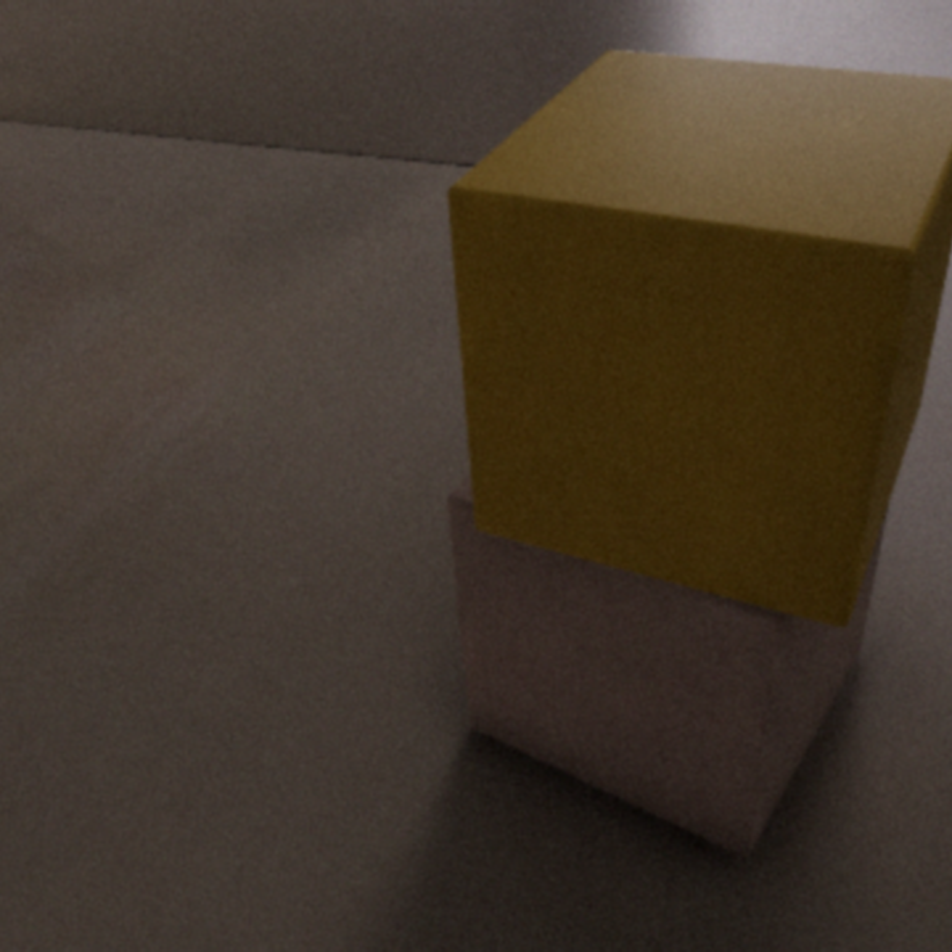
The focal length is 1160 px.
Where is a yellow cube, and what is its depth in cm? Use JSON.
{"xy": [641, 210], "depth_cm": 14.5}
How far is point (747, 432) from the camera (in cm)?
15.5
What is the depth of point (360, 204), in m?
0.44
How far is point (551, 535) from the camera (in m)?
0.18
